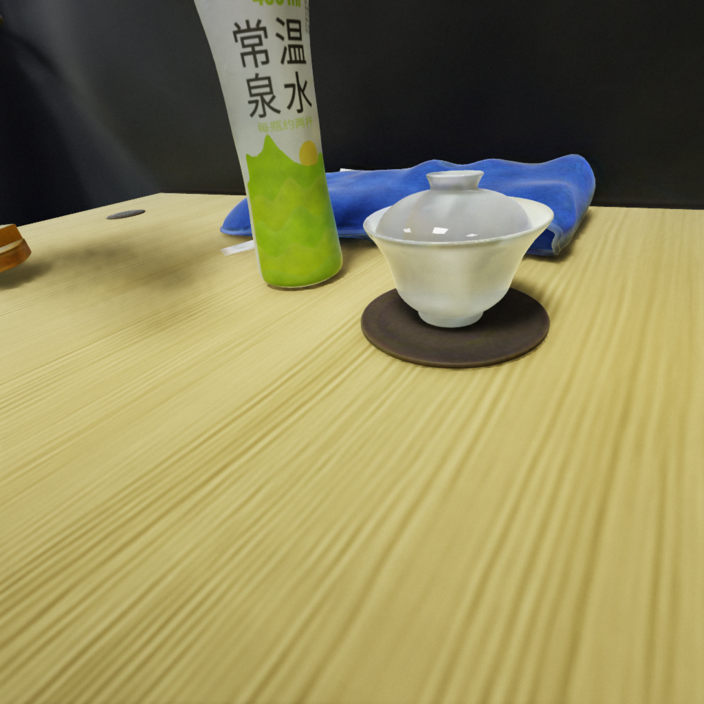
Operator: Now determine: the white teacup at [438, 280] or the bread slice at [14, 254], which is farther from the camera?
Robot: bread slice
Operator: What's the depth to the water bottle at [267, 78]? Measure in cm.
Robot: 21.2
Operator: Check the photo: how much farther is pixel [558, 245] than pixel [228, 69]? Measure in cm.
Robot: 4.6
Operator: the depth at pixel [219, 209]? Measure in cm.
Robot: 57.7
